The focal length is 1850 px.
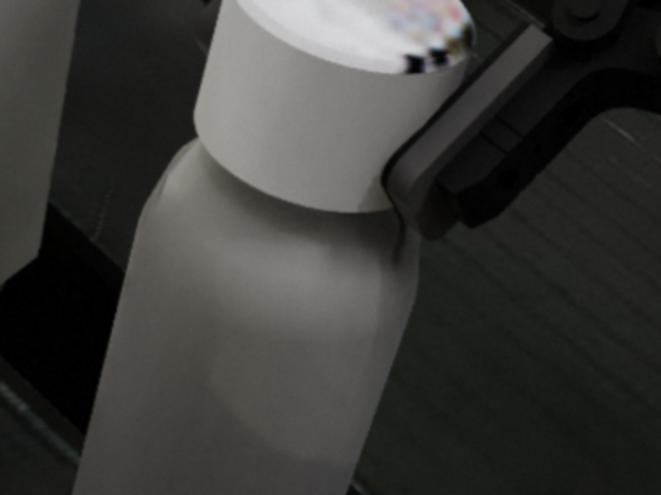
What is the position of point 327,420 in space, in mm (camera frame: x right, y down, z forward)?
(-1, 32, 342)

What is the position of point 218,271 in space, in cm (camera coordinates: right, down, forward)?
(-2.0, 0.4, 32.4)

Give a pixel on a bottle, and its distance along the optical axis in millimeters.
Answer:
[281, 267], 321 millimeters

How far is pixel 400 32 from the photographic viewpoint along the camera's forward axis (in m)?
0.310

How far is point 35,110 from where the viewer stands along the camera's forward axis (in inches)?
18.15

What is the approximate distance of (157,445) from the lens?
0.346 meters

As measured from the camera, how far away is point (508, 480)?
56.4 cm

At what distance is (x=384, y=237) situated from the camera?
1.083 feet

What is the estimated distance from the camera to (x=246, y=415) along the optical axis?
0.336 metres

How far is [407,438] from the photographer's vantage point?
1.862 feet

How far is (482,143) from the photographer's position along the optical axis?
1.025 ft
